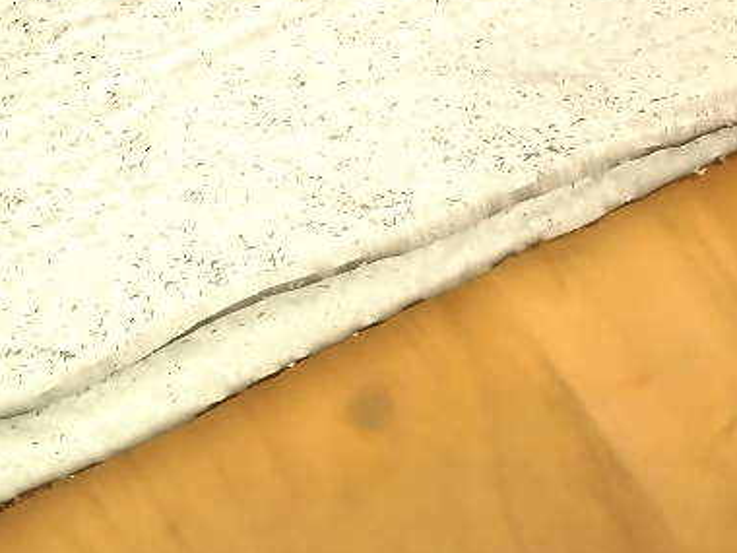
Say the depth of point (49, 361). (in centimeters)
approx. 22.8 centimeters
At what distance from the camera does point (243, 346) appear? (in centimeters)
approx. 23.0 centimeters
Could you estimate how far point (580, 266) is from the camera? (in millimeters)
approx. 238 millimeters
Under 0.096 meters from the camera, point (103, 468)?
no
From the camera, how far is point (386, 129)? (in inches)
approx. 9.4 inches
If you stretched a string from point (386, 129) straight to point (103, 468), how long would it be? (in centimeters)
approx. 8.1 centimeters
